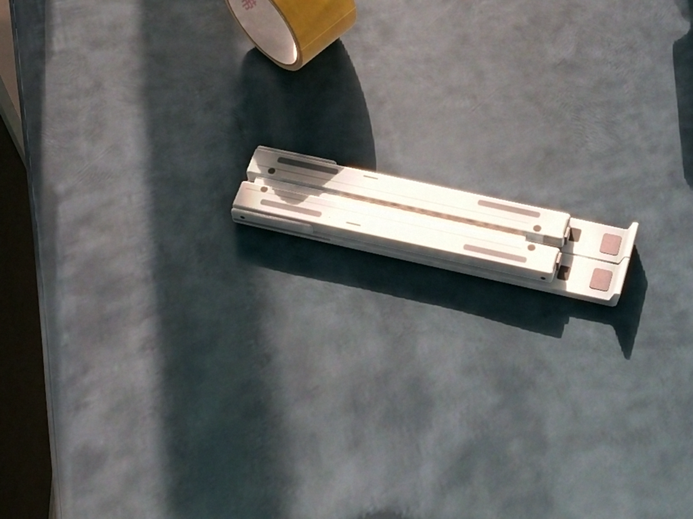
**Need depth of the white folded stand seen at (486, 229) from the camera. Give it in centimeters. Roughly is fine. Return JSON.**
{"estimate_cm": 106}

**How much farther into the scene does pixel (25, 210) lie than pixel (541, 274) (centimeters)? Roughly is fine. Return JSON.**
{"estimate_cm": 66}

**Distance of pixel (378, 218) from the lens (centimeters)? Roughly is fine. Return JSON.**
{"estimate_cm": 107}

**depth of pixel (49, 472)
Give it in centimeters. Roughly is fine. Return JSON.**
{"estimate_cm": 173}

